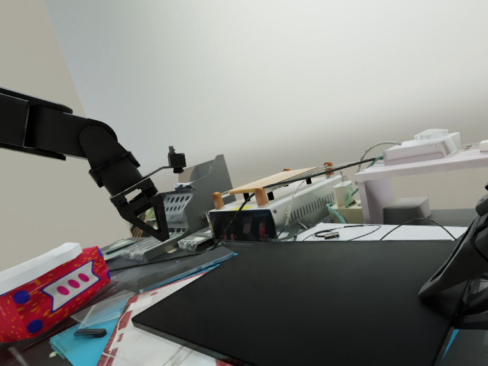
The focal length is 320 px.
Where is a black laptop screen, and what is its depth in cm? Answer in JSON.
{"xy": [363, 315], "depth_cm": 26.1}
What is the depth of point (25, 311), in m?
0.444
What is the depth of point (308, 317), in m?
0.281
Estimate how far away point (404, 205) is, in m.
0.554
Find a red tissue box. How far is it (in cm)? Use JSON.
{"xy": [11, 304], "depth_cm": 43.4}
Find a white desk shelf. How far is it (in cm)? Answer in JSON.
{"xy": [369, 188], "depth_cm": 53.9}
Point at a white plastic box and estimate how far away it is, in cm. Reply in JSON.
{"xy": [421, 148], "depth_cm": 48.6}
